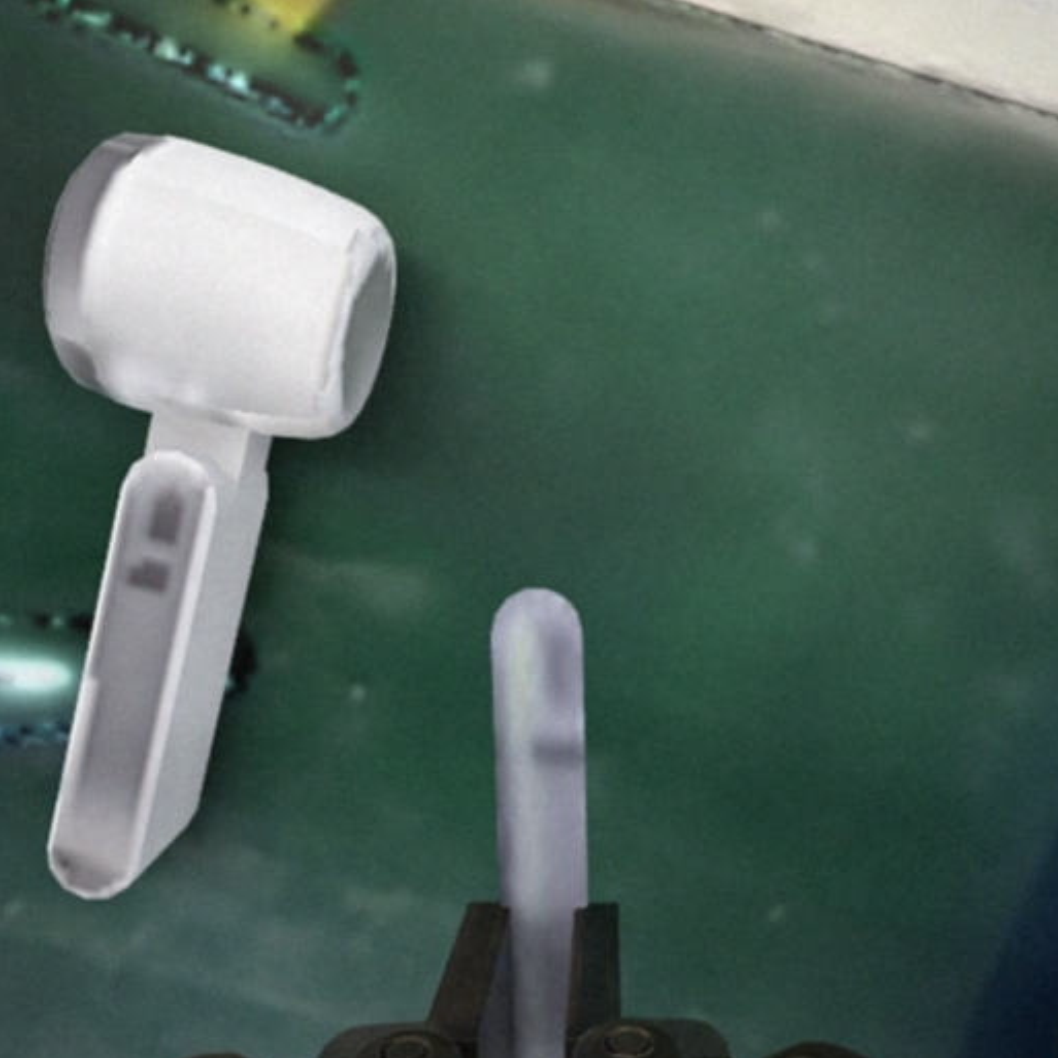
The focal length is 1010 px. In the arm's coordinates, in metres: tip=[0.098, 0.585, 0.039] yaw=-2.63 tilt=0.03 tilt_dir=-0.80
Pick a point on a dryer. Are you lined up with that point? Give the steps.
Dryer: pixel (298, 302)
Where the gripper would land: (577, 762)
Error right in the image ≈ -0.052 m
Error up in the image ≈ 0.111 m
Image right, in the arm's axes = (cos(yaw), sin(yaw)) = (cos(-2.63), sin(-2.63)) = (-0.872, -0.490)
Image up, in the arm's axes = (-sin(yaw), cos(yaw)) = (0.490, -0.872)
Move = error right × image right + error up × image up = -0.052 × (-0.872, -0.490) + 0.111 × (0.490, -0.872) = (0.100, -0.071) m
Goal = tip + move = (0.098, 0.585) + (0.100, -0.071) = (0.198, 0.514) m
Length of the move = √(0.100² + (-0.071)²) = 0.123 m
Lined up (within 0.02 m)? 0.123 ≥ 0.02, so no
